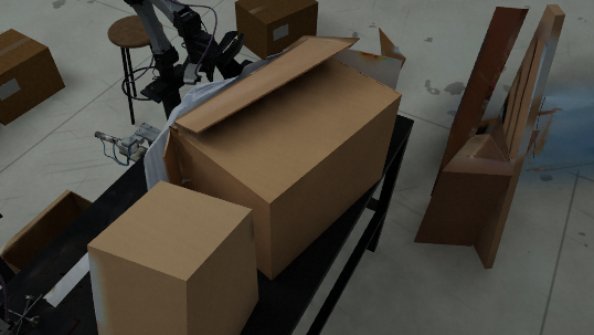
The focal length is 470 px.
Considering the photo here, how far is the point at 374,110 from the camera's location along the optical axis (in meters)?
1.321

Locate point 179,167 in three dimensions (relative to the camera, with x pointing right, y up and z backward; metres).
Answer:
(-0.339, 0.000, -1.354)

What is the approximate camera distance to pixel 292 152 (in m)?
1.205

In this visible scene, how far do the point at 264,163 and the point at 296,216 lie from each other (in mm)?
178

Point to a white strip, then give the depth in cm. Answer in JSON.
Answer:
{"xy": [65, 285], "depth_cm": 133.4}

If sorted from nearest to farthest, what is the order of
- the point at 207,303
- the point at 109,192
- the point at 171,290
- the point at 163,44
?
the point at 171,290 < the point at 207,303 < the point at 109,192 < the point at 163,44

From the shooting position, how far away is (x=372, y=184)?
160.8 centimetres

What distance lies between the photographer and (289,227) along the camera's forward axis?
49.49 inches

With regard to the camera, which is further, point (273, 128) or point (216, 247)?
point (273, 128)

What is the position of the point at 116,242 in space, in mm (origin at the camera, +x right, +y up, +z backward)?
(-384, -160, -991)

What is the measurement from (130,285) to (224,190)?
1.151 ft

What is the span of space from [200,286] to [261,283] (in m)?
0.400

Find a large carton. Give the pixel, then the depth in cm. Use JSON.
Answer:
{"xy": [304, 123], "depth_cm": 127.7}

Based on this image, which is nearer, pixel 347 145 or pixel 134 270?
pixel 134 270

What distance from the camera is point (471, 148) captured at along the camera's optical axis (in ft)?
7.218

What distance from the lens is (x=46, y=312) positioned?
1.281 metres

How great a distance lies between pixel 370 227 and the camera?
2.147 metres

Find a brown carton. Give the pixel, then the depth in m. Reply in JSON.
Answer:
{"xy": [167, 325], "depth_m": 0.998}

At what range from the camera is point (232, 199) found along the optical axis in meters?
1.231

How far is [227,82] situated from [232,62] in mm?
559
